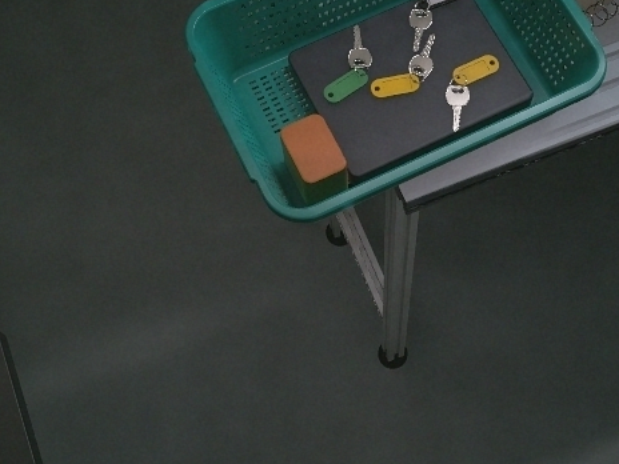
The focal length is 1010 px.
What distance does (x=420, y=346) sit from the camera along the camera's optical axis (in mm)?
1774

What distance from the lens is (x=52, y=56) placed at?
80.26 inches

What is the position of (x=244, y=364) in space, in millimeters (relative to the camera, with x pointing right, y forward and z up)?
(-113, 1781, -233)

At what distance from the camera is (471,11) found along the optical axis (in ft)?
3.519

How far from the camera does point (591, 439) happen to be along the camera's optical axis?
1696mm

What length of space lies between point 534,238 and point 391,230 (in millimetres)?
713

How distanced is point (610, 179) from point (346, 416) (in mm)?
660

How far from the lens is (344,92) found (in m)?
1.042

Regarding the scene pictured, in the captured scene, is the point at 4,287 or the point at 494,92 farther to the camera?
the point at 4,287

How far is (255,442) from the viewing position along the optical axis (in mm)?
1730

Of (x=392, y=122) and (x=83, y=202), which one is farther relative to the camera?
(x=83, y=202)

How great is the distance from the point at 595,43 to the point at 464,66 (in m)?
0.138

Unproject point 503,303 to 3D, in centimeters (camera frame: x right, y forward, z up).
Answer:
(34.5, 179.4, -12.7)

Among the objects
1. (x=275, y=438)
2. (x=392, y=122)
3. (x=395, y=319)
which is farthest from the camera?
(x=275, y=438)

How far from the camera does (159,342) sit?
5.926 ft

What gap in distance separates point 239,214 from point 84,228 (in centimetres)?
28.8

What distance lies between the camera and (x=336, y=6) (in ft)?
3.525
